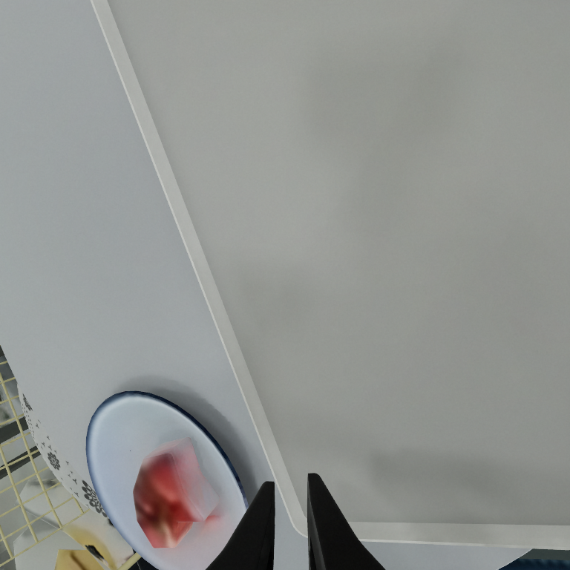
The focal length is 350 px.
1. i need the depth for pixel [186, 422]
Tell me briefly.
It's roughly 25.0 centimetres from the lens.
2. Estimate how far from the lens the wire chair at [21, 504] is. Tell me briefly.
Around 68.8 centimetres.
3. Along the viewing direction, how far away is pixel [317, 306]? Tell me briefly.
About 12.9 centimetres.
